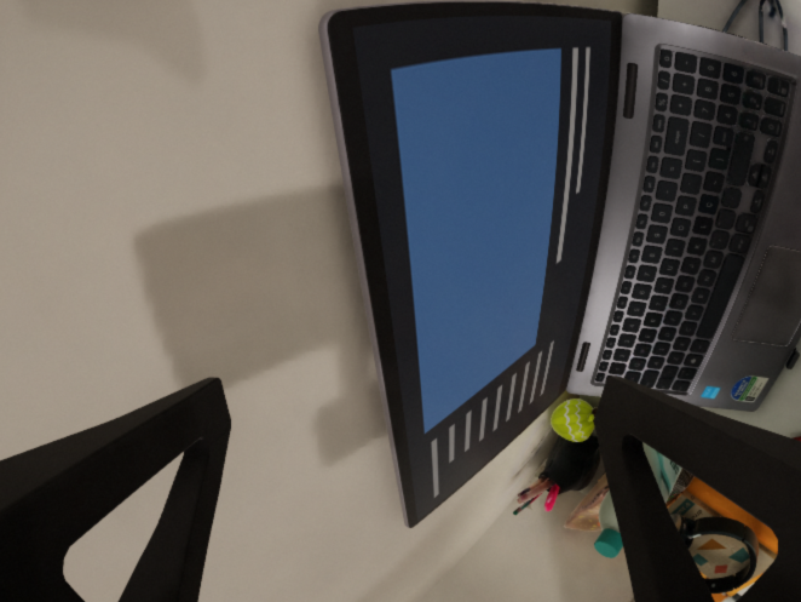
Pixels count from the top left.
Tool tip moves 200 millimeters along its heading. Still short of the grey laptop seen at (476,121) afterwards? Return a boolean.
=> False
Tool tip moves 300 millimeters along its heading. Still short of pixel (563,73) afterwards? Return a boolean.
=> False
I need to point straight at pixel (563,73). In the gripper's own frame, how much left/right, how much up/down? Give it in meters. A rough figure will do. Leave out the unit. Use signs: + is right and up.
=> [0.09, 0.09]
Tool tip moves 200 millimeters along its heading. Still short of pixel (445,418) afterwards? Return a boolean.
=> False
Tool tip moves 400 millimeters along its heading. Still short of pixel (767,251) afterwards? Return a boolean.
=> False
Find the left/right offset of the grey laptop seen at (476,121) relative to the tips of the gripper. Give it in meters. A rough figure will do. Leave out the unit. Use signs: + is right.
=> 0.03
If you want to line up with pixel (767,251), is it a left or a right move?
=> right
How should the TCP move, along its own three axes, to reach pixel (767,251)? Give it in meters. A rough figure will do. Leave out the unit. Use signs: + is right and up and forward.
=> [0.31, -0.01, 0.19]
